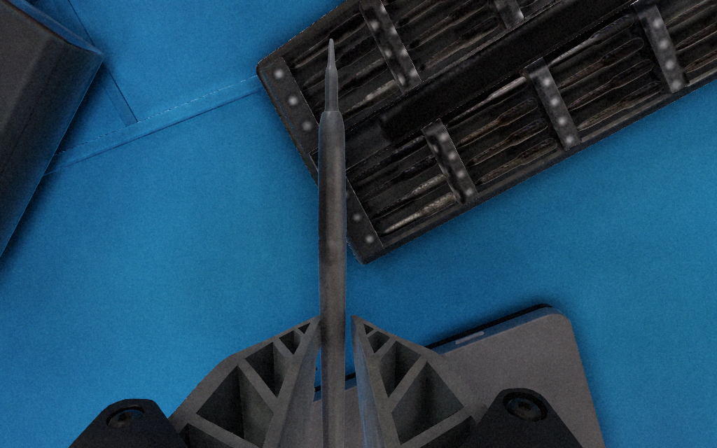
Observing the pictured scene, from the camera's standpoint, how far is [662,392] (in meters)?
0.172

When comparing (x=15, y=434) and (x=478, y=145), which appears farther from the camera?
(x=15, y=434)

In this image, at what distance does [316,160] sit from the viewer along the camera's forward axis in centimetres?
12.8

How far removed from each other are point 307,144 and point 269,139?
24 millimetres

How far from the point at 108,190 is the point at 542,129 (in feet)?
0.506

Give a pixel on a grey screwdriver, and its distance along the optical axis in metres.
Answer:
[336, 154], 0.096 metres

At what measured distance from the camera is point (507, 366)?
0.153 m

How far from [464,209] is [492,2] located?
0.064 metres

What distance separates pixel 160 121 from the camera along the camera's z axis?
0.438 feet

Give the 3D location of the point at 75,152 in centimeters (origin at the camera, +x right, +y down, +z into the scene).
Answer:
(-10.1, -2.6, 13.5)

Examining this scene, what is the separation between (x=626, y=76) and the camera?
0.121 metres

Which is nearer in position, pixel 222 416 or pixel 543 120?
pixel 222 416

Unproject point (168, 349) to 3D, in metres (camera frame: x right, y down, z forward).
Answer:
(-0.079, 0.052, 0.157)

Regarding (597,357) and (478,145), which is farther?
(597,357)

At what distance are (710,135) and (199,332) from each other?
214mm

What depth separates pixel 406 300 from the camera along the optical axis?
156 millimetres

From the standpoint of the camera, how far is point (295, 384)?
0.228ft

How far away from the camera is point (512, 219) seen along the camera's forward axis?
14.9 cm
